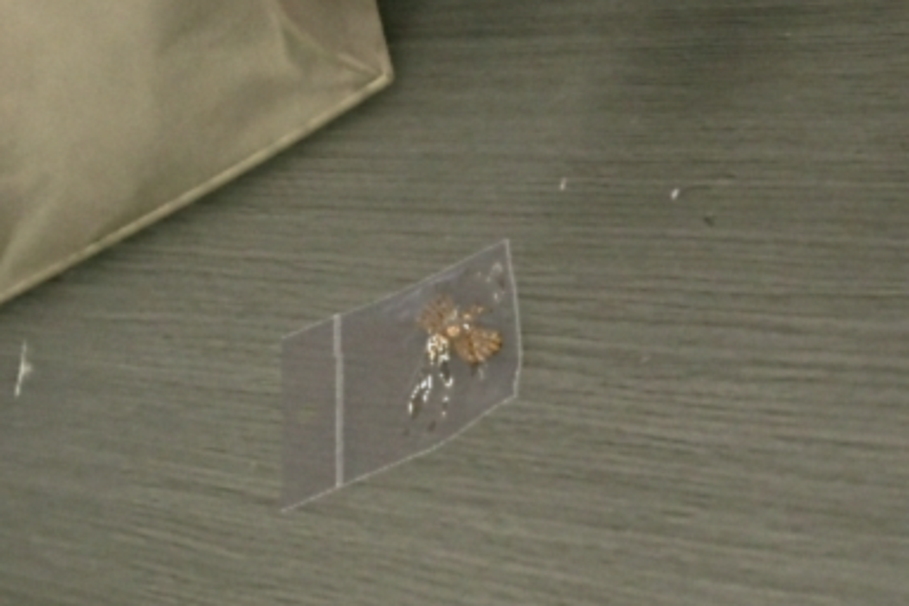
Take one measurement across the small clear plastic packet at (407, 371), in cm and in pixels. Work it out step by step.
Real span ≈ 6.5 cm
Opposite edges: (282, 426), (518, 323)
Span in the image = √((518 − 282)² + (426 − 323)²) = 257 px
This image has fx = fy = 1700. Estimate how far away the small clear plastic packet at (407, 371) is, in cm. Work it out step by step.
Distance = focal length × real span ÷ span in the image = 1700 × 6.5 ÷ 257 = 43.0 cm
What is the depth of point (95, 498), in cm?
43.0
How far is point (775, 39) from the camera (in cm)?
42.9
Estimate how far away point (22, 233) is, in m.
0.479
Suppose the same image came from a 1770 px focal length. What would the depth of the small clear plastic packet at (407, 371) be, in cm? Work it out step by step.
Distance = focal length × real span ÷ span in the image = 1770 × 6.5 ÷ 257 = 44.8 cm
